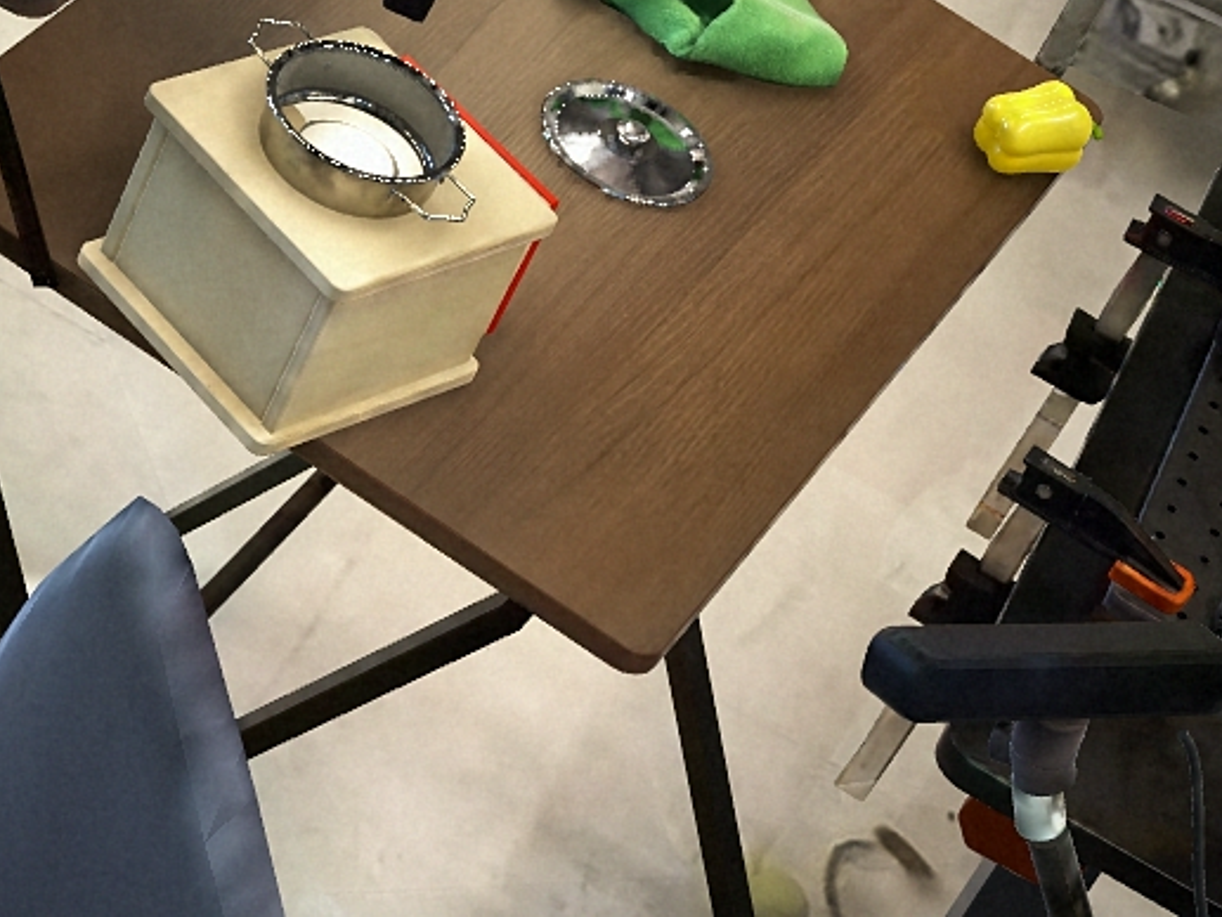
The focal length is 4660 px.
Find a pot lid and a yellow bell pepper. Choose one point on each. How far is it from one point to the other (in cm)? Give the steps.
Pot lid: at (608, 114), depth ≈ 249.0 cm
Yellow bell pepper: at (1036, 133), depth ≈ 256.4 cm
Difference in the image plane ≈ 23.9 cm
Depth difference = 256.4 - 249.0 = 7.4 cm
Total distance = √(difference in the image plane² + depth difference²) = √(23.9² + 7.4²) = 25.0 cm
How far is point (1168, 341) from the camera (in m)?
2.514
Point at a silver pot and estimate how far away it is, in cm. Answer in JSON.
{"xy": [381, 109], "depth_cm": 223.5}
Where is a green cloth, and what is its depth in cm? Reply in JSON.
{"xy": [696, 8], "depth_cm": 258.5}
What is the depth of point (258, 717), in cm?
233.3
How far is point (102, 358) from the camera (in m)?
3.308
